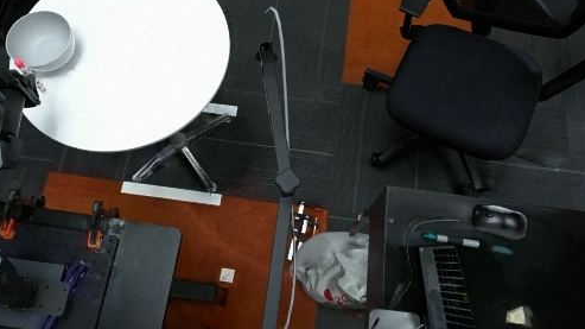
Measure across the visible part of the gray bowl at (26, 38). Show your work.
True size: about 18.0 cm
Opposite edges: (5, 40), (74, 40)
Size in the image = 74 - 5 = 69 px
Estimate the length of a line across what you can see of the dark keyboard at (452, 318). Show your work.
True size: about 10.0 cm
Opposite edges: (424, 325), (472, 314)
Size in the image = sqrt((472 - 424)^2 + (325 - 314)^2) = 49 px
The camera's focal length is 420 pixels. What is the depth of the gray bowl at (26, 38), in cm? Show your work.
Distance = focal length * true size / size in the image = 420 * 18.0 / 69 = 109.6 cm
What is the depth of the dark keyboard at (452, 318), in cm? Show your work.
Distance = focal length * true size / size in the image = 420 * 10.0 / 49 = 85.7 cm
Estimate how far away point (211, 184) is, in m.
1.764
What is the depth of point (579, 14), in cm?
133.4
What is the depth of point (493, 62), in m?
1.418
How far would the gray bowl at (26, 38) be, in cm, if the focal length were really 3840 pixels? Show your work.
Distance = focal length * true size / size in the image = 3840 * 18.0 / 69 = 1001.7 cm
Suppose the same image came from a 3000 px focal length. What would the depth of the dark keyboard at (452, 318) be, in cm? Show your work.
Distance = focal length * true size / size in the image = 3000 * 10.0 / 49 = 612.2 cm
